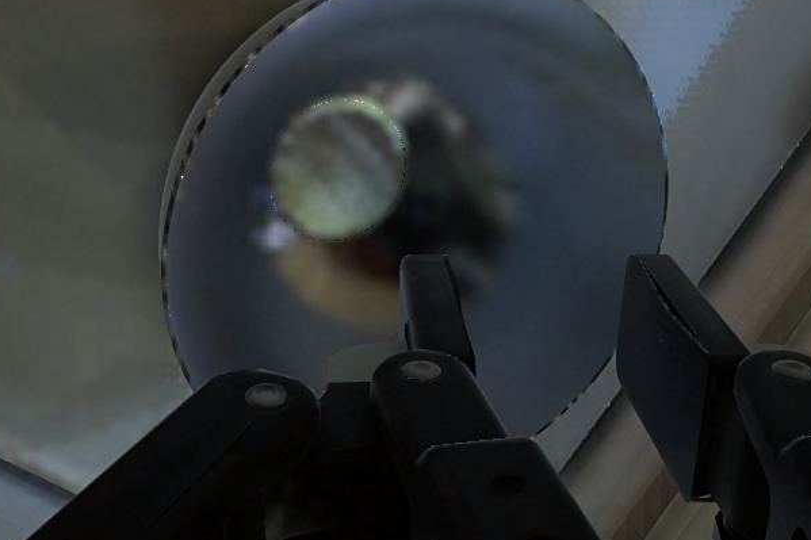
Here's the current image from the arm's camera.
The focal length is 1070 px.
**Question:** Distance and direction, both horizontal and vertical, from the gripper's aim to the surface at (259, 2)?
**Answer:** Left 4.9 centimeters and up 3.3 centimeters.

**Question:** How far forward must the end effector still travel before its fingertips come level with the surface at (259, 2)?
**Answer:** About 10.7 centimeters.

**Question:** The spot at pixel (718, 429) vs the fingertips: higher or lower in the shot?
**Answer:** Lower.

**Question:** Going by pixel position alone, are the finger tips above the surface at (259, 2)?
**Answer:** No.

